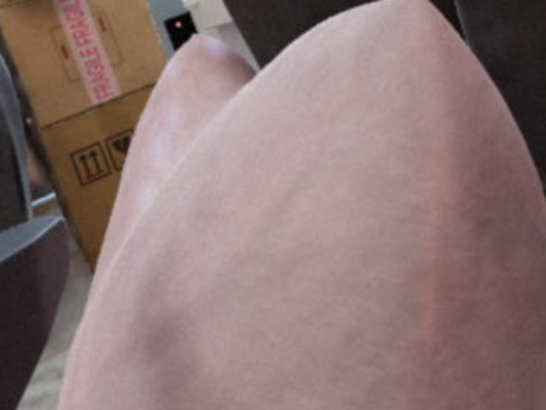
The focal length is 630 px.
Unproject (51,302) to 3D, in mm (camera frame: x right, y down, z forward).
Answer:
(-36, 16, 101)

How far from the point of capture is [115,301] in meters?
0.133

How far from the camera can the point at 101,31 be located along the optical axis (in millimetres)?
964

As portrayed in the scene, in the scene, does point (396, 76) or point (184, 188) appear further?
point (184, 188)

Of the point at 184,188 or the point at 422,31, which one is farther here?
the point at 184,188

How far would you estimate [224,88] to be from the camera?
334mm

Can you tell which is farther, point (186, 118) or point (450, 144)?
point (186, 118)

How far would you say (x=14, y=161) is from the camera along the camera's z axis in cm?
77.2

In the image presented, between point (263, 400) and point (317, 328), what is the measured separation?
13 mm

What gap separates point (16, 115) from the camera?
829 mm

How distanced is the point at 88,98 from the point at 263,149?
94.9 cm

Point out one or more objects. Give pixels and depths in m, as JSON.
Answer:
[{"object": "cardboard box", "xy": [95, 43], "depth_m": 0.963}]

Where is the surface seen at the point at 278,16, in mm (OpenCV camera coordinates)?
(3, -100, 331)

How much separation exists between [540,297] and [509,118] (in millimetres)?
22

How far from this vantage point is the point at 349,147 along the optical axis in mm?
70

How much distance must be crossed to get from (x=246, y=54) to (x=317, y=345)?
855 mm

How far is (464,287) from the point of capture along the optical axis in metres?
0.066

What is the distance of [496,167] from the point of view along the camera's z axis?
68 mm
